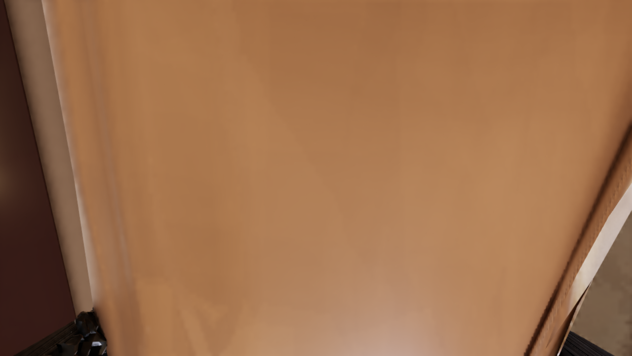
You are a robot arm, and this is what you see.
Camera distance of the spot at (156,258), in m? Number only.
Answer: 0.063
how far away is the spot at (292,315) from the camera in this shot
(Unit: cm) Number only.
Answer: 6.0
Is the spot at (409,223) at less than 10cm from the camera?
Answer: Yes
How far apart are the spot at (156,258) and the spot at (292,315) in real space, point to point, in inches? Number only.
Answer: 0.9
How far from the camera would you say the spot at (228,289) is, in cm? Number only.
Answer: 6.1
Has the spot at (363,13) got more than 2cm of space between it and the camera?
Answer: Yes
